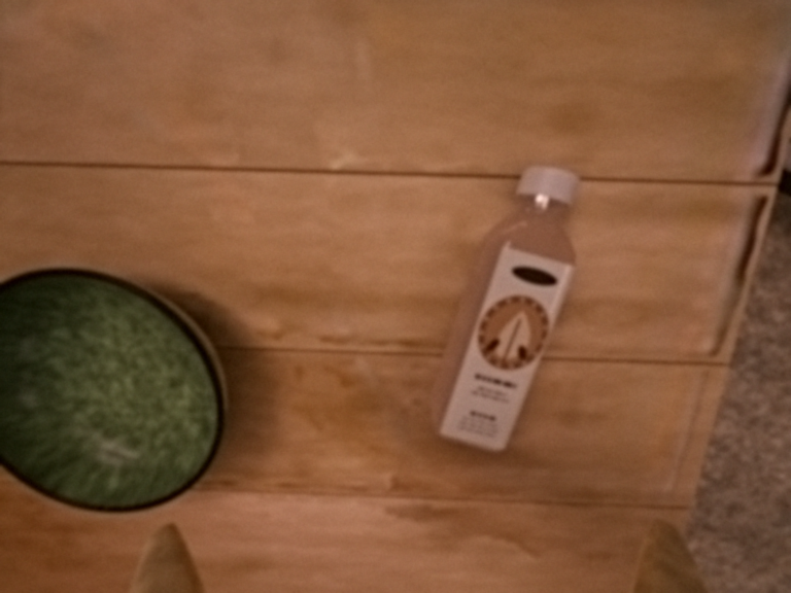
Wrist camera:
Measured only along the gripper's pointing direction, how far away from the fingertips is the bottle at column 532, row 258? Report lengths in cm.
9.5 cm.
How close are the fingertips to the green bowl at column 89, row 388, distance-wise? Report lengths in cm.
32.0 cm.
How should I move, left or right, to get my gripper in line with the bottle at column 532, row 258?
Right.
